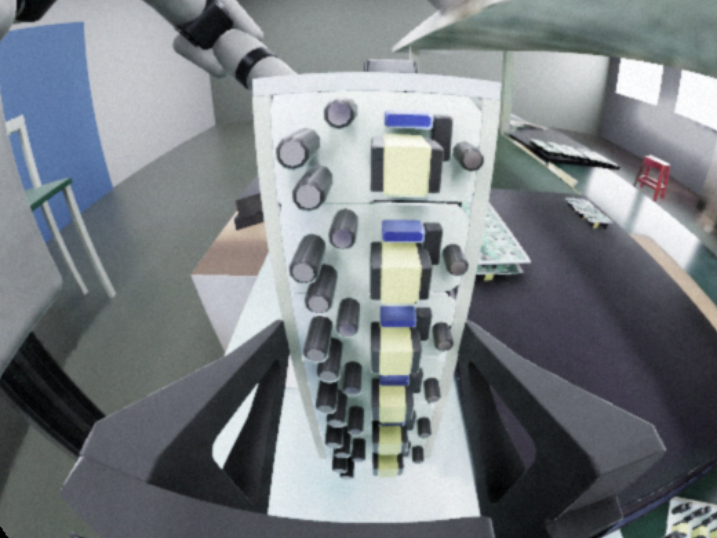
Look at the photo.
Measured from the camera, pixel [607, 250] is 15.2 inches away.
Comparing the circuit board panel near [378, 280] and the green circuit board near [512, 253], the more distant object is the green circuit board.
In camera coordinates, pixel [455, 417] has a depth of 10.9 inches.
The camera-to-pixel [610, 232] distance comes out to 16.9 inches.
